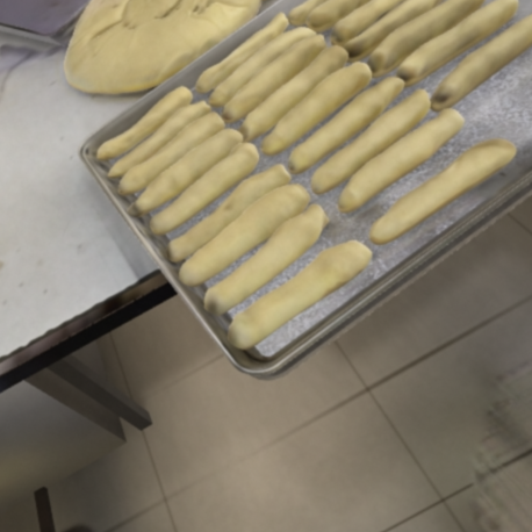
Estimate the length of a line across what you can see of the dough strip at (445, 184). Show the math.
True size: about 14.6 cm
Edges: (369, 236), (510, 141)
Apparent size = sqrt((510 - 369)^2 + (236 - 141)^2) = 170 px
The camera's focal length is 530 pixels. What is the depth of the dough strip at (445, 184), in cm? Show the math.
Distance = focal length * true size / apparent size = 530 * 14.6 / 170 = 45.5 cm
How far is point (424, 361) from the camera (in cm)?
136.3
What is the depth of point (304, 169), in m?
0.557
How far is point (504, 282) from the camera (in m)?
1.401
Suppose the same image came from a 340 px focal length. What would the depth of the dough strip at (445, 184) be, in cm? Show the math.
Distance = focal length * true size / apparent size = 340 * 14.6 / 170 = 29.2 cm
